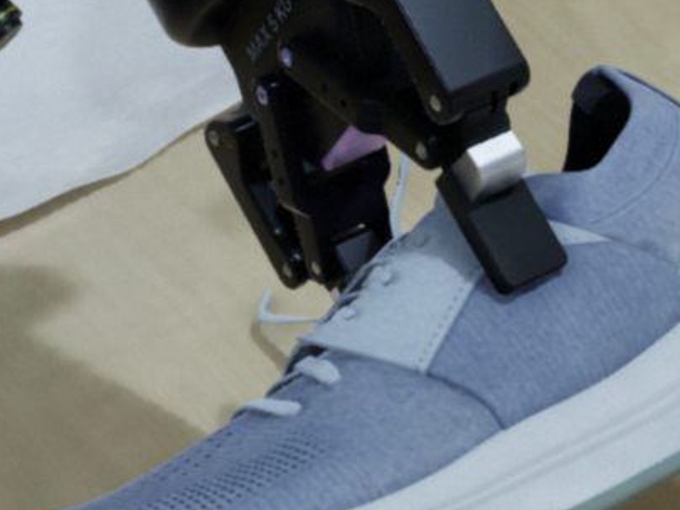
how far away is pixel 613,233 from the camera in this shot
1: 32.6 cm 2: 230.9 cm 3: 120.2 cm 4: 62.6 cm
4: 62.6 cm
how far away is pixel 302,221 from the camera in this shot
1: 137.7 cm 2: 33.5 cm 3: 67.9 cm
3: 67.9 cm
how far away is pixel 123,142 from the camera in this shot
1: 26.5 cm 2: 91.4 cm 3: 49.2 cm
2: 91.4 cm
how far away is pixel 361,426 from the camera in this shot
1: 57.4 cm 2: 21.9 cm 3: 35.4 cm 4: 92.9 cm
1: 57.4 cm
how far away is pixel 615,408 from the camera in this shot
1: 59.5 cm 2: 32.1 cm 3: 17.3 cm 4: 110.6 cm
1: 59.5 cm
